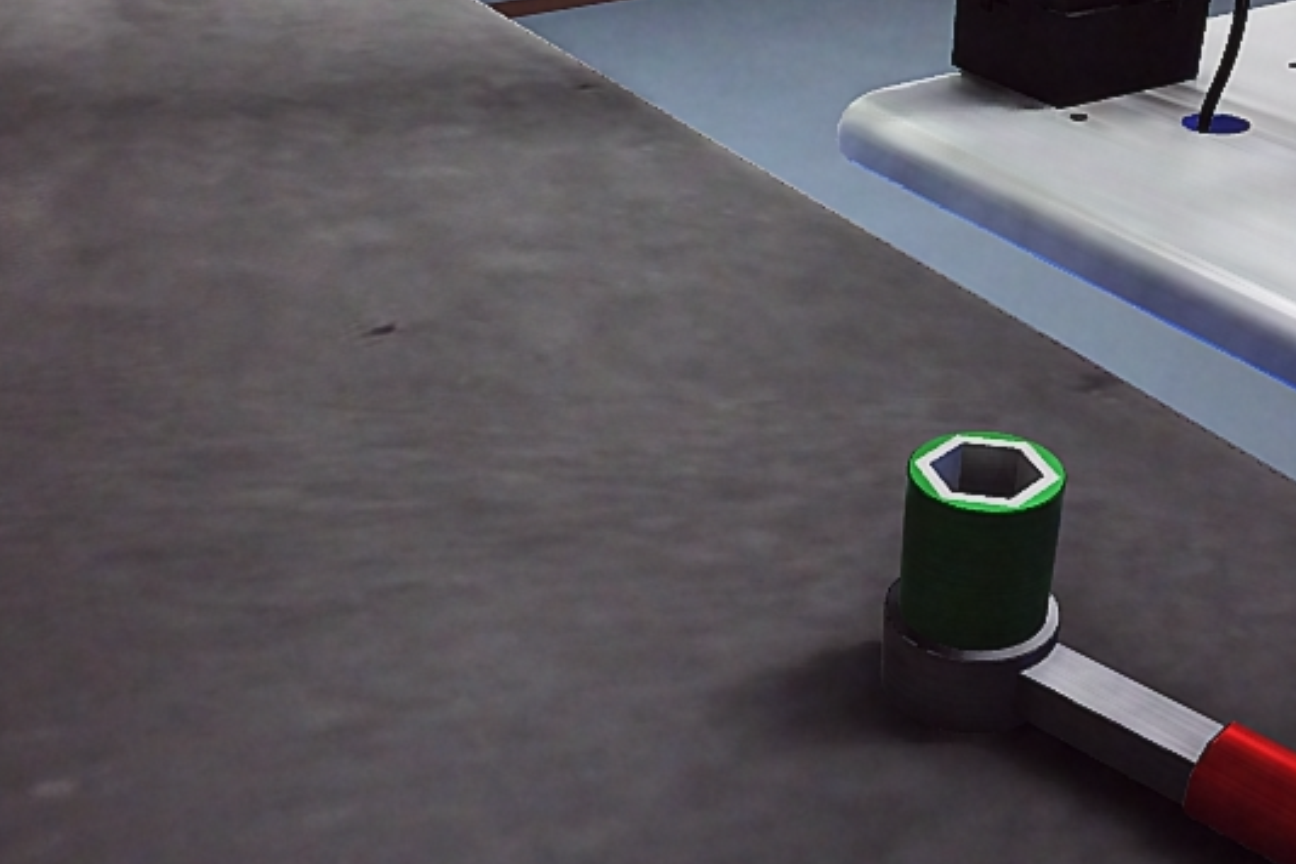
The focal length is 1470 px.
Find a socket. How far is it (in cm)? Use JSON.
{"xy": [969, 535], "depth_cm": 20.0}
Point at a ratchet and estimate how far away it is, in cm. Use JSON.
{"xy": [1212, 777], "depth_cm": 19.3}
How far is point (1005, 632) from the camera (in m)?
0.209
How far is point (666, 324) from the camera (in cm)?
33.5
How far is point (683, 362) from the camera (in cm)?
31.9
